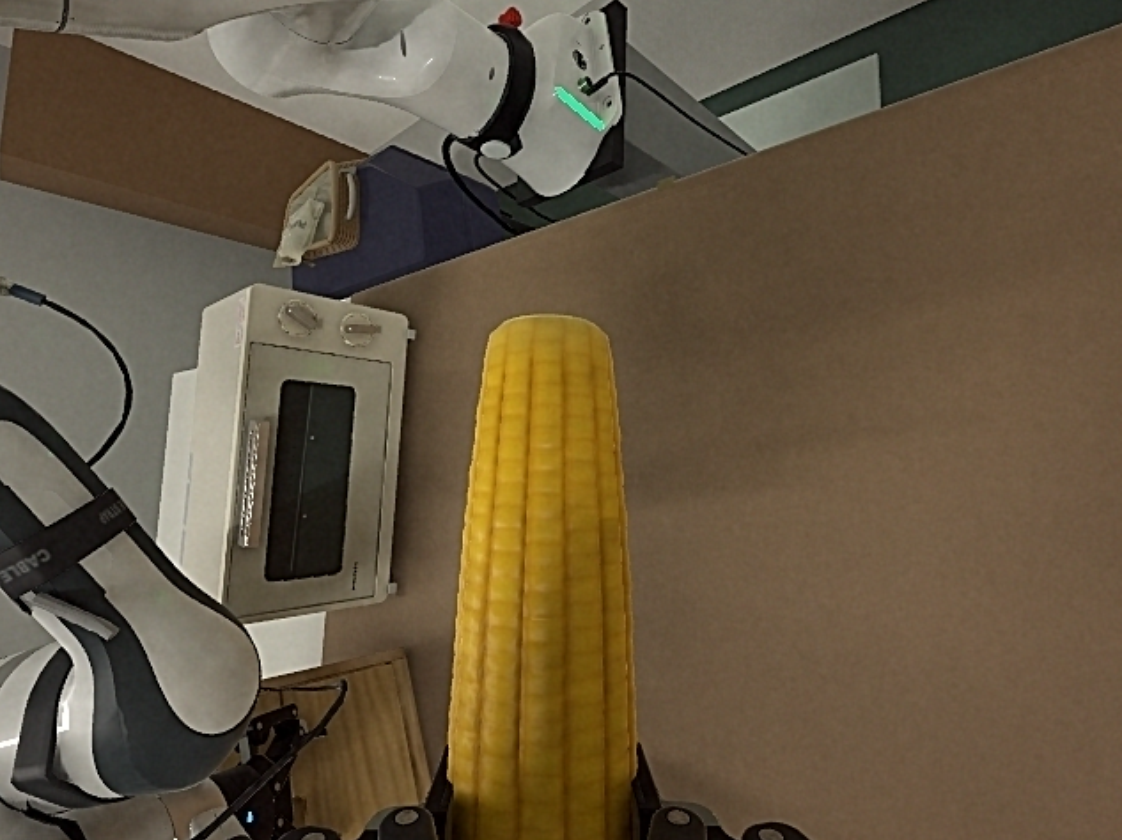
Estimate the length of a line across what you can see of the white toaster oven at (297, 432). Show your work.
Physical size ≈ 35.8 cm
Edges: (284, 618), (308, 294)
Size in pixels = √((308 - 284)² + (618 - 294)²) = 325 px
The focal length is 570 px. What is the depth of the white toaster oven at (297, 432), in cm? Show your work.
Distance from the camera = focal length × physical size / size in pixels = 570 × 35.8 / 325 = 62.8 cm
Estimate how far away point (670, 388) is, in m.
0.452
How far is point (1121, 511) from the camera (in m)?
0.267
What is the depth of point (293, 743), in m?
0.521
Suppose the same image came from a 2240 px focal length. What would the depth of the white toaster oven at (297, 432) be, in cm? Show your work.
Distance from the camera = focal length × physical size / size in pixels = 2240 × 35.8 / 325 = 246.7 cm
